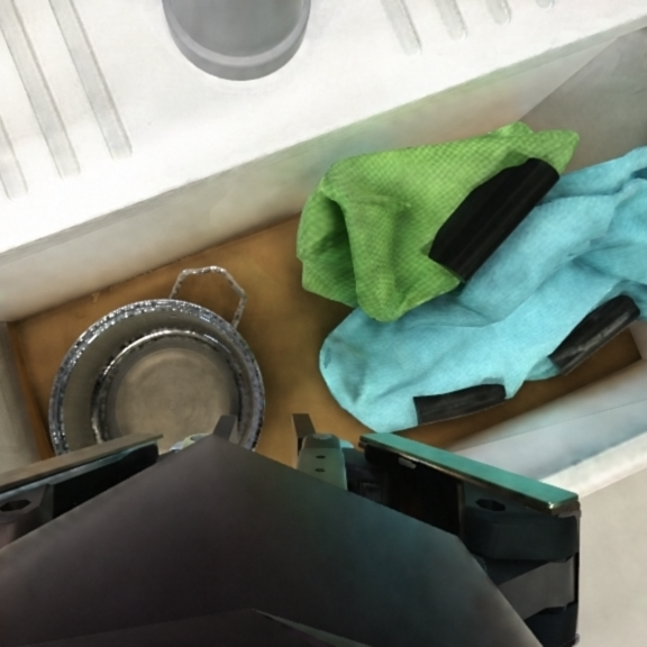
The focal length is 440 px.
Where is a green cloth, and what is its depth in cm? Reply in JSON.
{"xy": [446, 229], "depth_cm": 16.8}
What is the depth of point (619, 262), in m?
0.197
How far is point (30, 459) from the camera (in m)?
0.220
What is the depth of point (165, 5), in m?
0.144
